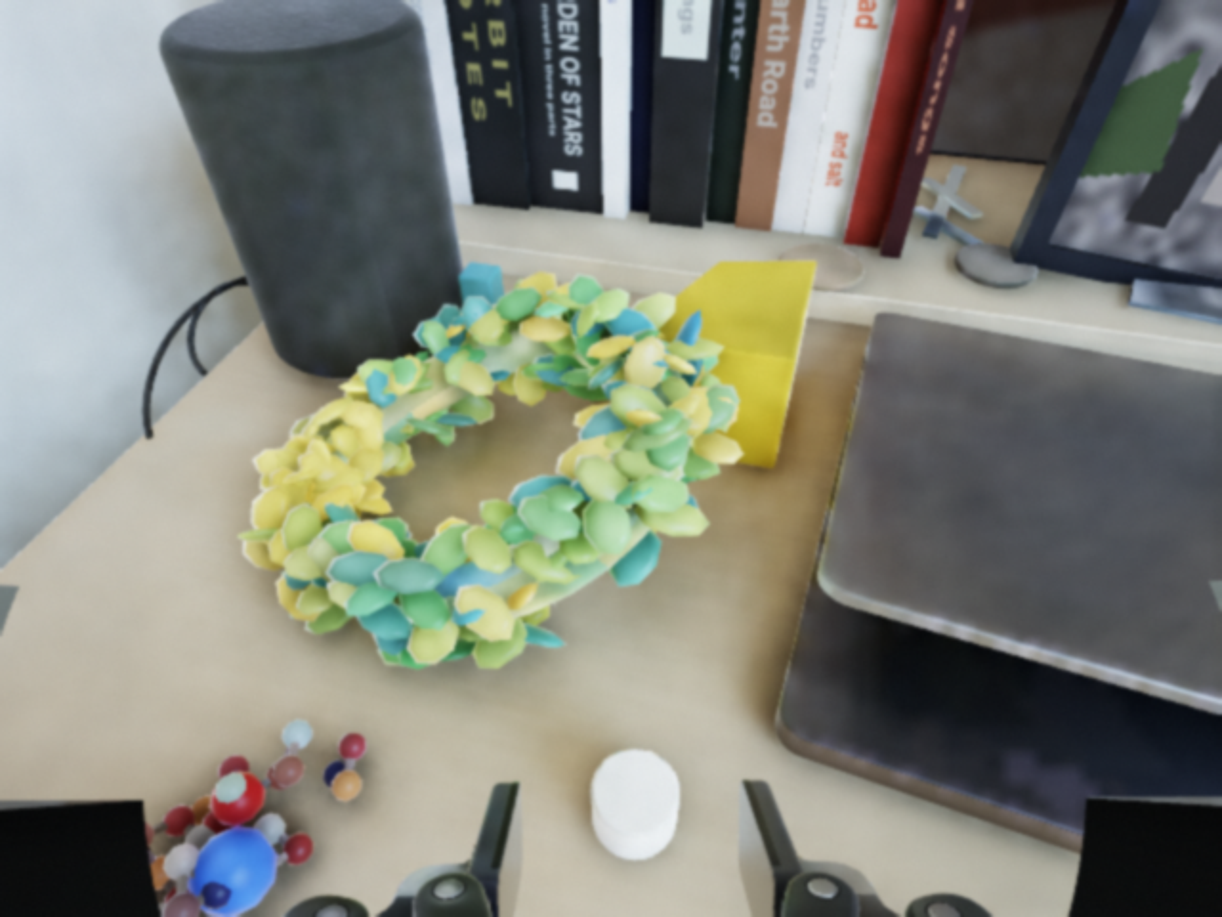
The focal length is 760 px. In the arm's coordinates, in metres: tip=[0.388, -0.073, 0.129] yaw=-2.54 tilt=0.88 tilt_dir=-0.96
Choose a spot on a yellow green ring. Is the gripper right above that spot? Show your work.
Yellow green ring: pixel (552, 518)
Going straight down, the gripper lands at: (627, 895)
Gap right in the image ≈ -0.024 m
Gap up in the image ≈ 0.085 m
Image right, in the arm's axes = (cos(yaw), sin(yaw)) = (cos(-2.54), sin(-2.54)) = (-0.824, -0.566)
Image up, in the arm's axes = (-sin(yaw), cos(yaw)) = (0.566, -0.824)
Move = gap right × image right + gap up × image up = -0.024 × (-0.824, -0.566) + 0.085 × (0.566, -0.824) = (0.068, -0.056) m
New position = tip + move = (0.388, -0.073) + (0.068, -0.056) = (0.456, -0.129) m
Distance to move = √(0.068² + (-0.056)²) = 0.088 m
Lined up (within 0.02 m)? 0.088 ≥ 0.02, so no
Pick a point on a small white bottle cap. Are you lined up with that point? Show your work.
Small white bottle cap: pixel (642, 805)
Going straight down, the gripper lands at: (627, 895)
Gap right in the image ≈ 0.004 m
Gap up in the image ≈ 0.018 m
Image right, in the arm's axes = (cos(yaw), sin(yaw)) = (cos(-2.54), sin(-2.54)) = (-0.824, -0.566)
Image up, in the arm's axes = (-sin(yaw), cos(yaw)) = (0.566, -0.824)
Move = gap right × image right + gap up × image up = 0.004 × (-0.824, -0.566) + 0.018 × (0.566, -0.824) = (0.007, -0.017) m
New position = tip + move = (0.388, -0.073) + (0.007, -0.017) = (0.395, -0.090) m
Distance to move = √(0.007² + (-0.017)²) = 0.018 m
Lined up (within 0.02 m)? 0.018 < 0.02, so yes
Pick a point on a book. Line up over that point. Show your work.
Book: pixel (495, 25)
Going straight down, the gripper lands at: (627, 895)
Gap right in the image ≈ -0.069 m
Gap up in the image ≈ 0.391 m
Image right, in the arm's axes = (cos(yaw), sin(yaw)) = (cos(-2.54), sin(-2.54)) = (-0.824, -0.566)
Image up, in the arm's axes = (-sin(yaw), cos(yaw)) = (0.566, -0.824)
Move = gap right × image right + gap up × image up = -0.069 × (-0.824, -0.566) + 0.391 × (0.566, -0.824) = (0.278, -0.283) m
New position = tip + move = (0.388, -0.073) + (0.278, -0.283) = (0.666, -0.356) m
Distance to move = √(0.278² + (-0.283)²) = 0.397 m
Lined up to begin with (within 0.02 m)? 0.397 ≥ 0.02, so no
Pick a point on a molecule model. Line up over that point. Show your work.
Molecule model: pixel (214, 854)
Going straight down, the gripper lands at: (627, 895)
Gap right in the image ≈ -0.112 m
Gap up in the image ≈ 0.003 m
Image right, in the arm's axes = (cos(yaw), sin(yaw)) = (cos(-2.54), sin(-2.54)) = (-0.824, -0.566)
Image up, in the arm's axes = (-sin(yaw), cos(yaw)) = (0.566, -0.824)
Move = gap right × image right + gap up × image up = -0.112 × (-0.824, -0.566) + 0.003 × (0.566, -0.824) = (0.094, 0.061) m
New position = tip + move = (0.388, -0.073) + (0.094, 0.061) = (0.482, -0.012) m
Distance to move = √(0.094² + 0.061²) = 0.112 m
Lined up to begin with (within 0.02 m)? 0.112 ≥ 0.02, so no
